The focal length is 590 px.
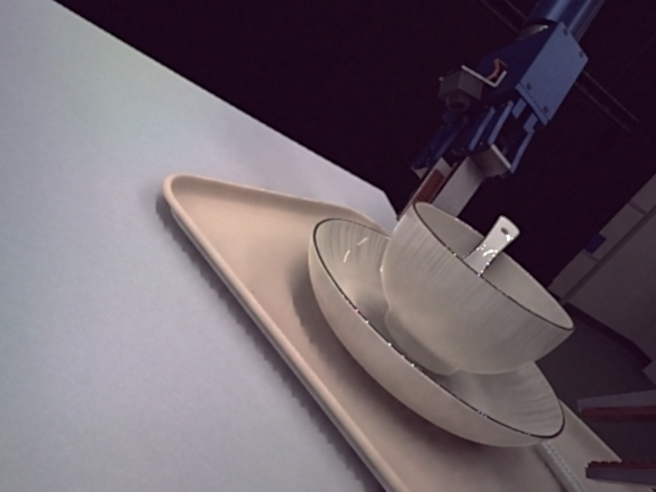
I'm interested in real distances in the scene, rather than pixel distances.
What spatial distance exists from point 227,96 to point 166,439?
1.492 meters

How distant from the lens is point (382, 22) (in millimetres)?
1591

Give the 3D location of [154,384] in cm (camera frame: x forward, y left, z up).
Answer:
(21.6, 6.4, -5.1)

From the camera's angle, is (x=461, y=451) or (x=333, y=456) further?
(x=461, y=451)

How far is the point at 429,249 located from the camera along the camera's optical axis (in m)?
0.316

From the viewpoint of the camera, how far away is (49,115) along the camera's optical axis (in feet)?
1.112

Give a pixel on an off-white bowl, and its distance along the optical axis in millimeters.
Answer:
[450,294], 308 millimeters

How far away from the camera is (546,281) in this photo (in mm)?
2073

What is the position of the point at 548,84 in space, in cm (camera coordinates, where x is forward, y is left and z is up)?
(45.9, -16.7, 12.2)

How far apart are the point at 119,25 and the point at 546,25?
1.177 meters

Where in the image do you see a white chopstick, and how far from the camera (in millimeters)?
(543, 448), 374 millimeters

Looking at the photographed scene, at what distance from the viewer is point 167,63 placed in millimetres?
1505

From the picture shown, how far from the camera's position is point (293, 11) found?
1522 millimetres

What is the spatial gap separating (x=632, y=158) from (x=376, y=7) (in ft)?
2.489

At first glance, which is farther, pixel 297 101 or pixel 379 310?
pixel 297 101

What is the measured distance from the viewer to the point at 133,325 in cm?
23.6

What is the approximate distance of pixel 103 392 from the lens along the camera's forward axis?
0.197 meters

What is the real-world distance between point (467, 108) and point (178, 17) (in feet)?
3.909

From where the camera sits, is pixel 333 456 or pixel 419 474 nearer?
pixel 333 456

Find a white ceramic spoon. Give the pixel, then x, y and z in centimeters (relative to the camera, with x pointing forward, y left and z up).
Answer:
[484,251], at (39.6, -10.3, -0.3)

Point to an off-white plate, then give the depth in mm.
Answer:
(505,420), 352 mm
